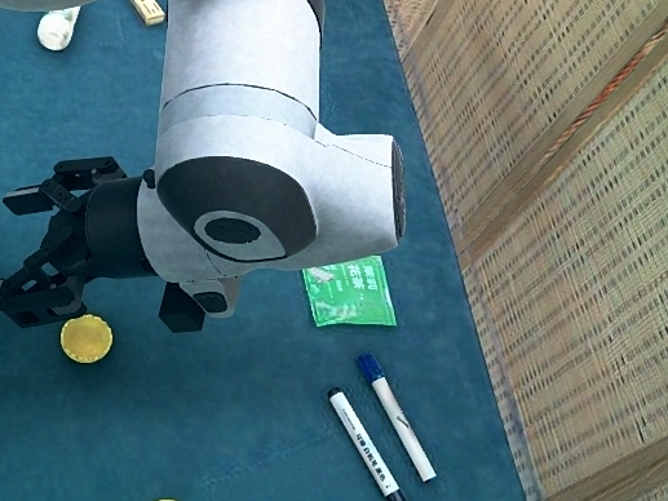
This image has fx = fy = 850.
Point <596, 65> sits 126.2 cm from the camera.
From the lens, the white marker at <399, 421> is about 85.2 cm away.
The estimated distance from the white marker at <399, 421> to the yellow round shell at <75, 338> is 32.9 cm.
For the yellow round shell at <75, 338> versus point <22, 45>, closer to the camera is the yellow round shell at <75, 338>.
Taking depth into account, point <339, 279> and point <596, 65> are 58.7 cm apart.
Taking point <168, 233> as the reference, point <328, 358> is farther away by 31.5 cm.
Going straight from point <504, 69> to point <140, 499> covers 104.6 cm.
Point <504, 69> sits 150.0 cm from the camera.
